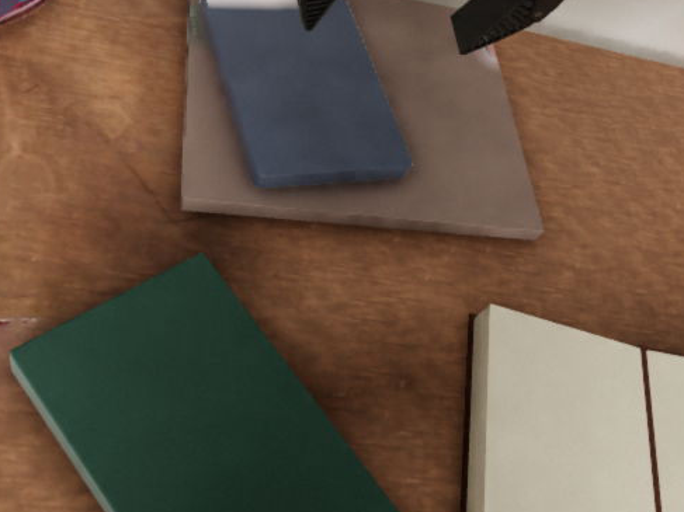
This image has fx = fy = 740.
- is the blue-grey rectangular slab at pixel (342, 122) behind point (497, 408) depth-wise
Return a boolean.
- True
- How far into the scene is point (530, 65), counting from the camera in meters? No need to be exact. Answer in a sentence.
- I'd estimate 0.60 m.
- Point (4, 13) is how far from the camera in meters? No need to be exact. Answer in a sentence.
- It's about 0.43 m away.
